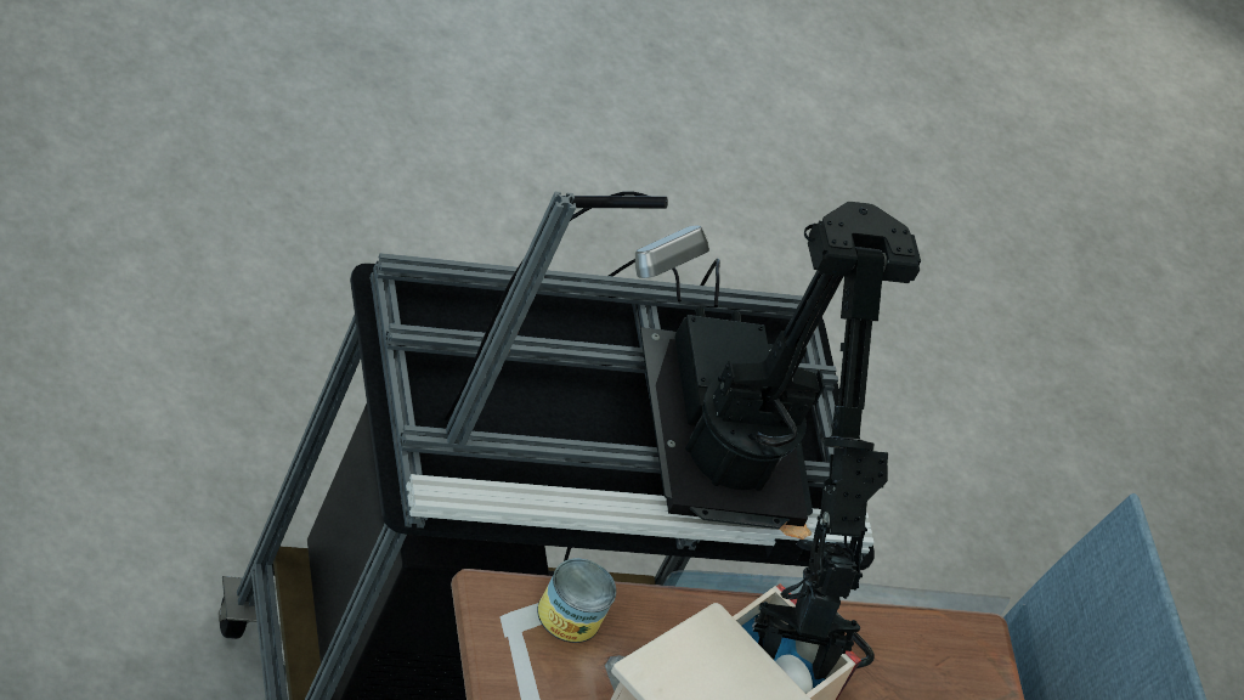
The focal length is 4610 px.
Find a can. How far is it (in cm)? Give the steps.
Position in the image: (594, 592)
Edge pixels: (557, 637), (596, 563)
Span in pixels = √((596 - 557)² + (637 - 563)²) = 84 px
Actual span ≈ 8.2 cm
Depth = focal length × actual span / span in pixels = 4610 × 8.2 / 84 = 450.0 cm
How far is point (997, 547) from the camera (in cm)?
567.8
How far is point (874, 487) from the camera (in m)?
4.393
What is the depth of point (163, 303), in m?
5.503
